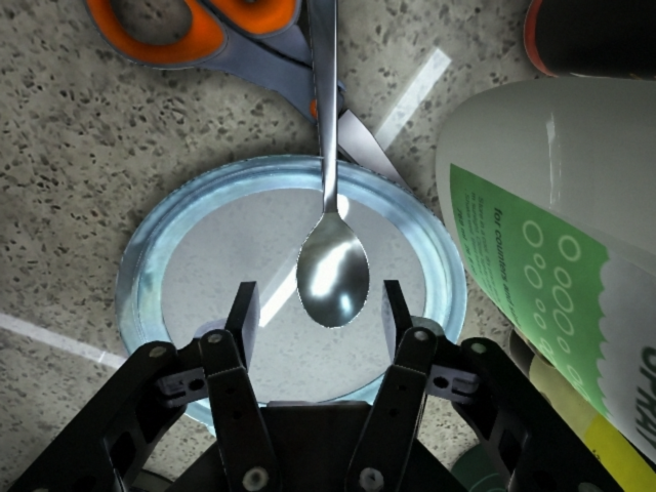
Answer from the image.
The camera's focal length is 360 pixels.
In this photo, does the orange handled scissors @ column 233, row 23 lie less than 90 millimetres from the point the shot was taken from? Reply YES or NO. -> NO
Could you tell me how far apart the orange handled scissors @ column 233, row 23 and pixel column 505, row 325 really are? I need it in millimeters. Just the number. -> 227
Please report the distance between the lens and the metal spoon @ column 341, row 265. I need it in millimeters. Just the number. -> 199
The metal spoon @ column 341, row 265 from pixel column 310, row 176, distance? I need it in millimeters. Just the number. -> 55
